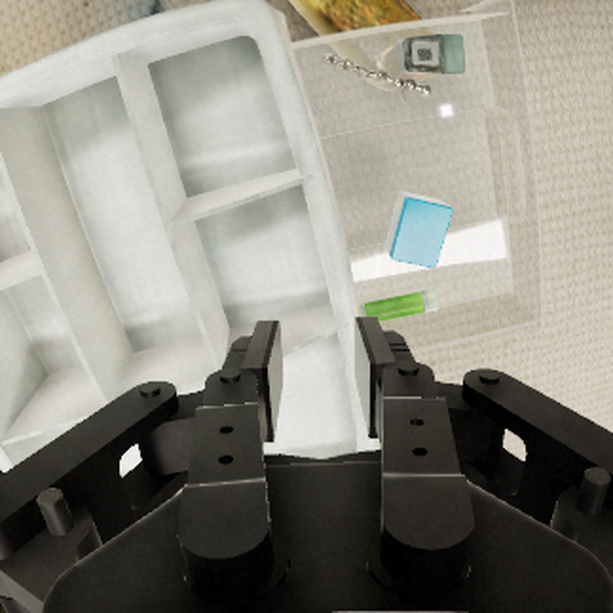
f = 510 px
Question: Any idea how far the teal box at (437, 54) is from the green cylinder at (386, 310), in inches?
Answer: It's about 6.6in.

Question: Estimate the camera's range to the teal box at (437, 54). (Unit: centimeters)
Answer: The depth is 25.9cm.

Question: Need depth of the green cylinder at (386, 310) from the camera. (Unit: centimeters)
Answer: The green cylinder at (386, 310) sits about 33.5cm away.

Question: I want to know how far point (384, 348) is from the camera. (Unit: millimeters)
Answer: Point (384, 348) sits about 132mm away.

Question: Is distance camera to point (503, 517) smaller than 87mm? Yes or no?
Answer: yes

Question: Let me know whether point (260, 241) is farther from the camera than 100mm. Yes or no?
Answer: yes

